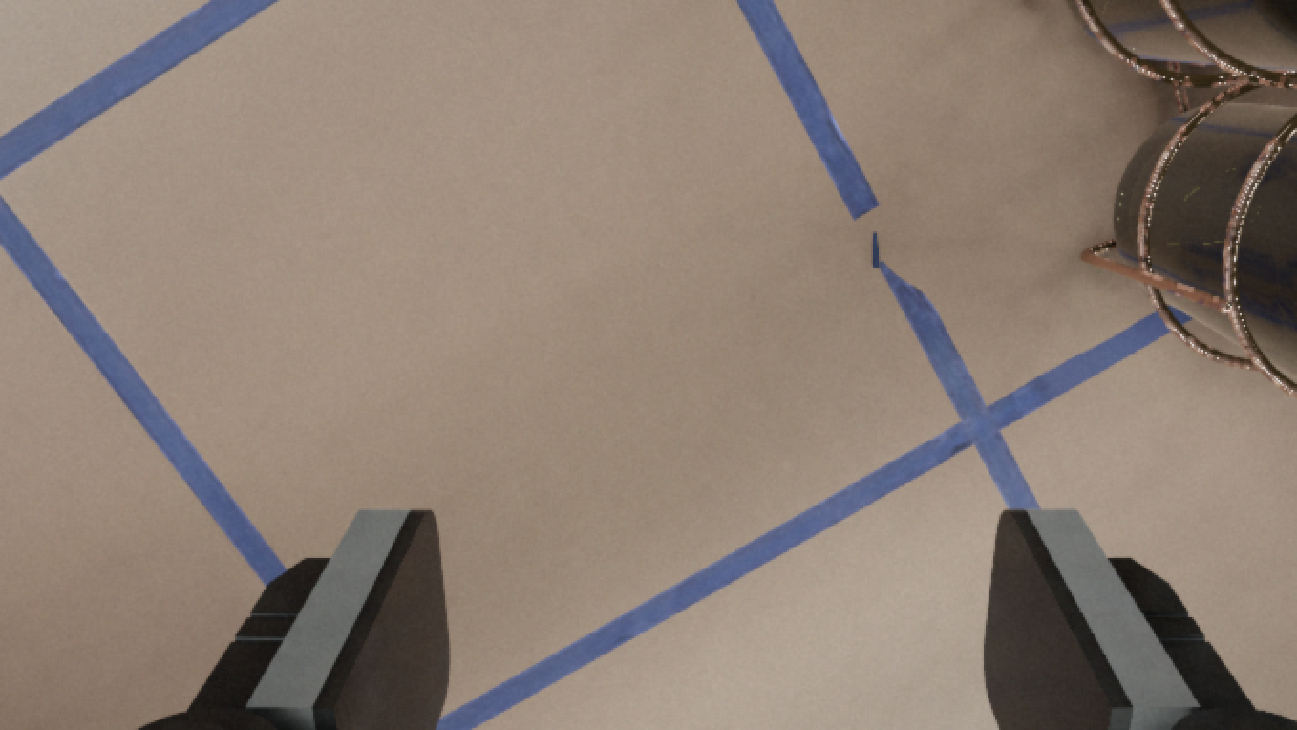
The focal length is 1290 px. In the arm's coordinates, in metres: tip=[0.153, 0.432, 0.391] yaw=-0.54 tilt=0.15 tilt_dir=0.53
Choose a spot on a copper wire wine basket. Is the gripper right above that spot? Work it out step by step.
Copper wire wine basket: at (1234, 65)
Where the gripper would land: (639, 242)
Offset right in the picture ≈ 0.140 m
Offset up in the picture ≈ 0.054 m
Picture right, in the arm's axes = (cos(yaw), sin(yaw)) = (cos(-0.54), sin(-0.54)) = (0.858, -0.514)
Picture up, in the arm's axes = (-sin(yaw), cos(yaw)) = (0.514, 0.858)
Move = offset right × picture right + offset up × picture up = 0.140 × (0.858, -0.514) + 0.054 × (0.514, 0.858) = (0.148, -0.026) m
New position = tip + move = (0.153, 0.432) + (0.148, -0.026) = (0.301, 0.406) m
Length of the move = √(0.148² + (-0.026)²) = 0.150 m
Lined up (within 0.02 m)? 0.150 ≥ 0.02, so no
